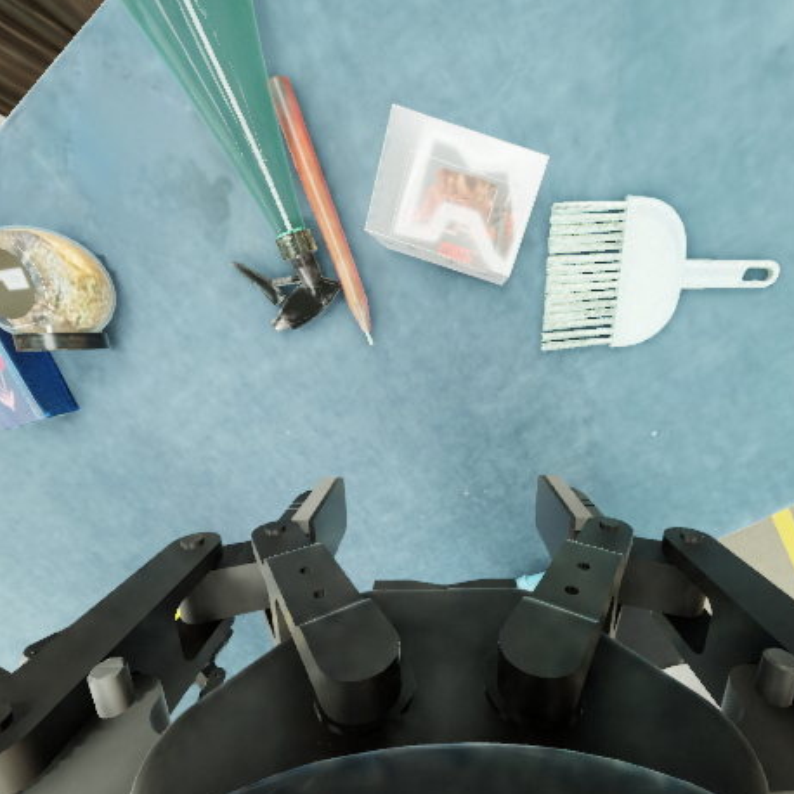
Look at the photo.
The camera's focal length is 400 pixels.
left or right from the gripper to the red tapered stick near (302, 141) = left
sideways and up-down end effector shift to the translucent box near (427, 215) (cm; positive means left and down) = (0.7, -13.6)
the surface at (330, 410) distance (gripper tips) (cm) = 28.8
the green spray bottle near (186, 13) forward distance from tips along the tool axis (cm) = 19.1
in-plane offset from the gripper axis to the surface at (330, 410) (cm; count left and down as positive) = (11.0, 2.1)
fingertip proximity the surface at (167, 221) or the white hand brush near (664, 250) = white hand brush near (664, 250)
